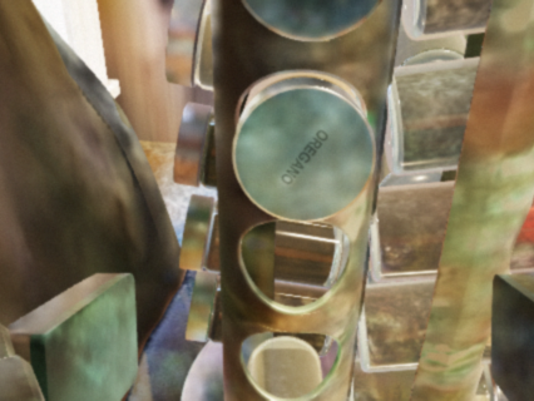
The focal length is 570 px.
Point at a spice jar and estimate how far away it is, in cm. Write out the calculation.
Location: (298, 174)
Edges: (303, 72), (303, 222)
Size in pixels = 222 - 72 = 150 px
Actual size: about 4.7 cm
Depth = focal length * actual size / size in pixels = 570 * 4.7 / 150 = 17.9 cm
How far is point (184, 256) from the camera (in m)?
0.318
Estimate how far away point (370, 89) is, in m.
0.199
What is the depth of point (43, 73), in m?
0.442
